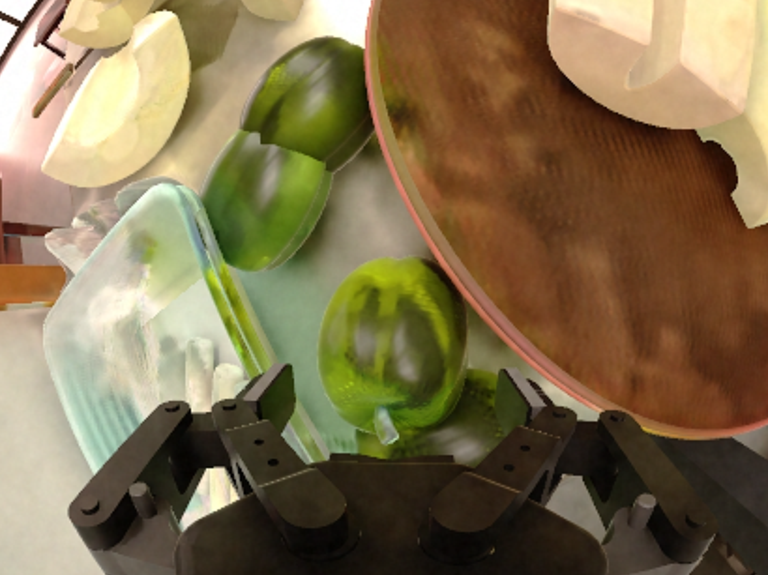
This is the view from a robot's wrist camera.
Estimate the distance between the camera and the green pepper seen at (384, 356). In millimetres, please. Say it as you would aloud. one hundred fifty-four millimetres
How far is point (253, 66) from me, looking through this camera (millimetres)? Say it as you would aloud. two hundred sixty-five millimetres
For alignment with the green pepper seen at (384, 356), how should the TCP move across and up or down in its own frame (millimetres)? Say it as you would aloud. left by five millimetres / up by nine millimetres
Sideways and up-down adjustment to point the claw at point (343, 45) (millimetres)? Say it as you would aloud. left by thirty-four millimetres / up by one hundred eighty-two millimetres
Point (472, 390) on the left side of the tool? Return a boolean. false
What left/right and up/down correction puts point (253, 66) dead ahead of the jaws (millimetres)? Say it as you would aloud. left by one hundred thirty-six millimetres / up by two hundred twenty-three millimetres
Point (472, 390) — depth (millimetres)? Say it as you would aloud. one hundred eighty-seven millimetres
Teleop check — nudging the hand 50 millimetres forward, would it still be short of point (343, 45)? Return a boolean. true
